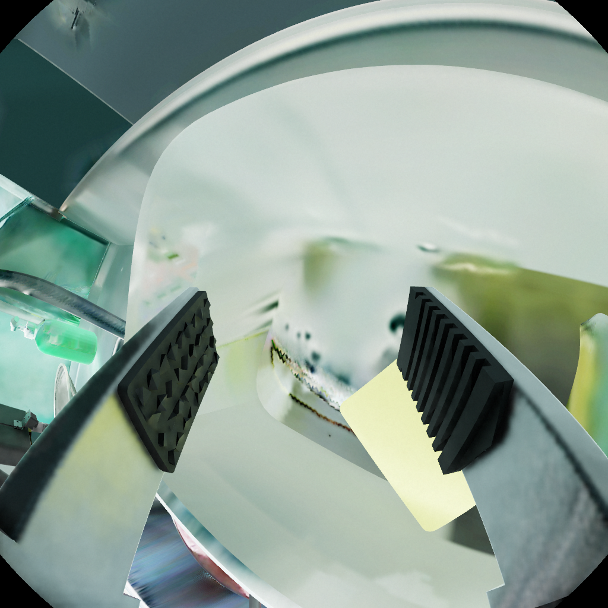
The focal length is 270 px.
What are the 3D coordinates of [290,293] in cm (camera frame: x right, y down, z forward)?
(-1.0, -0.8, 19.9)

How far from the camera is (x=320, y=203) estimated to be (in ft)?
0.461

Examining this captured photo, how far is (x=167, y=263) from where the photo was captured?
0.127 metres

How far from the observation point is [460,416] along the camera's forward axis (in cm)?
3.9

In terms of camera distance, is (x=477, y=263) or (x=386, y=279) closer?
(x=477, y=263)

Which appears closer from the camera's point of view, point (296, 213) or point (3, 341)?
point (296, 213)

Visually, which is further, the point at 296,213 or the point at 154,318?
the point at 296,213

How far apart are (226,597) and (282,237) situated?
63.8cm

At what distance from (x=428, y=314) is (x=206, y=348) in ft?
0.172

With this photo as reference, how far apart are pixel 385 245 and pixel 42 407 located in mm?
757

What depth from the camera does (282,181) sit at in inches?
5.20

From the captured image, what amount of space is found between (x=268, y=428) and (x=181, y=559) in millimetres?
552

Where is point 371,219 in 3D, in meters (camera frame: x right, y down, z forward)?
(0.036, -0.045, 0.136)

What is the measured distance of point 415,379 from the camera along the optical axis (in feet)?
0.205

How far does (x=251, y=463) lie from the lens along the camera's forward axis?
0.129 meters

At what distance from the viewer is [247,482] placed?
113 millimetres

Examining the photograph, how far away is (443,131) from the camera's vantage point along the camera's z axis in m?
0.065
